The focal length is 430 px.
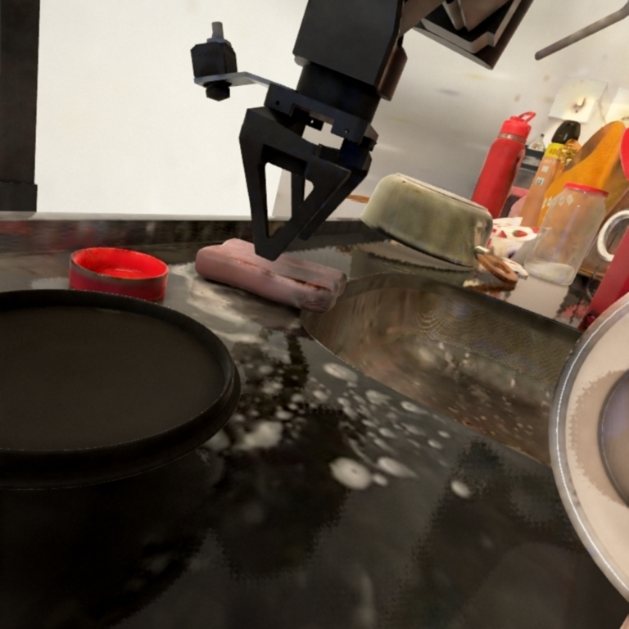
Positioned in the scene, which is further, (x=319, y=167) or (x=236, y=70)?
(x=236, y=70)

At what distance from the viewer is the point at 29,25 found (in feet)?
1.61

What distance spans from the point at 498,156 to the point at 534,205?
14.1 centimetres

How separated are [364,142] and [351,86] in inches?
1.69

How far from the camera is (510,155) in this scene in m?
0.97

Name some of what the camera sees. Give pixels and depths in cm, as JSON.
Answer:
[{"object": "red drinking bottle", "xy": [493, 180], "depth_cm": 99.3}, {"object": "pink sponge", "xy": [296, 276], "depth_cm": 31.4}, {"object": "clear jar", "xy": [556, 250], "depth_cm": 76.9}]

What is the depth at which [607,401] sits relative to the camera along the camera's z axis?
6.73 inches

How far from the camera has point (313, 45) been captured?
0.26 m

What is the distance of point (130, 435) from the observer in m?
0.12

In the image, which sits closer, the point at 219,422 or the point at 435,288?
the point at 219,422

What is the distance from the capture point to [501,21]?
1.222ft

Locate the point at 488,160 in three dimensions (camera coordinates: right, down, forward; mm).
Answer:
(404, -358, 1000)

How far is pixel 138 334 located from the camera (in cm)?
16.9

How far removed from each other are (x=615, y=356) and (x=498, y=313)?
425 millimetres

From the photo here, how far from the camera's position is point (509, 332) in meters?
0.53

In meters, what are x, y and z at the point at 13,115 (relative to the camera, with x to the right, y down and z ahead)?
(-0.356, -0.236, 0.510)

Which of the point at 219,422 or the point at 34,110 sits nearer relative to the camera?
the point at 219,422

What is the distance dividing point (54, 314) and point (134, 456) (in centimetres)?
8.8
